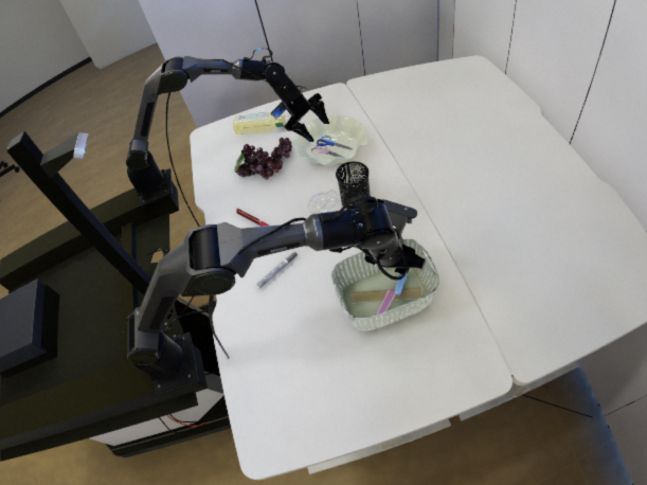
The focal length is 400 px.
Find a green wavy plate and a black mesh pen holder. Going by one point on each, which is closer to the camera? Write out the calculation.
Green wavy plate: at (340, 126), depth ≈ 116.6 cm
Black mesh pen holder: at (364, 183), depth ≈ 95.7 cm
Comparison: 95.7 < 116.6
Closer to the camera: black mesh pen holder
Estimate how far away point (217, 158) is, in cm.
121.8
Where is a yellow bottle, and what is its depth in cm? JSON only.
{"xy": [247, 120], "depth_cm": 120.4}
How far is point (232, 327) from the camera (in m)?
0.919
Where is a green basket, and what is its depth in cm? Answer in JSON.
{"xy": [397, 311], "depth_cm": 80.1}
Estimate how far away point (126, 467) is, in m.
1.500
